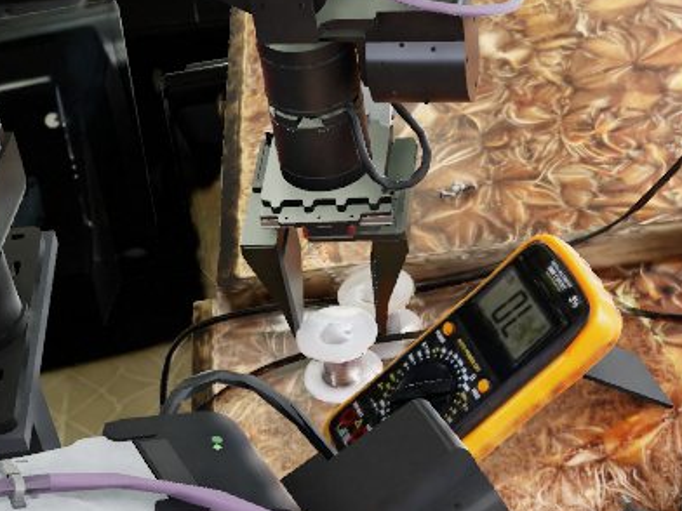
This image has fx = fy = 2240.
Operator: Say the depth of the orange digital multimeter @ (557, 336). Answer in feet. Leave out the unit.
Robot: 4.2
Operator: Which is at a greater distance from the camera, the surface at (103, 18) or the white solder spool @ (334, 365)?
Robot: surface at (103, 18)
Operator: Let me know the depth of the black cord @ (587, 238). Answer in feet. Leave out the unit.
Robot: 4.8
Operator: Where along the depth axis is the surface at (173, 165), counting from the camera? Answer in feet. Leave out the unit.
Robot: 10.7
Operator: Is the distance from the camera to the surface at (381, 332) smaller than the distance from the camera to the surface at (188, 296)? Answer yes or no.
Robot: Yes.
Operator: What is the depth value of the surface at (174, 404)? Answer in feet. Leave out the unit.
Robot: 3.0
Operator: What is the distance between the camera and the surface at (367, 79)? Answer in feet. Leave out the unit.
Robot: 4.2
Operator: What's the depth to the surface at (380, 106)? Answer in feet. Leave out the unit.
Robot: 4.6
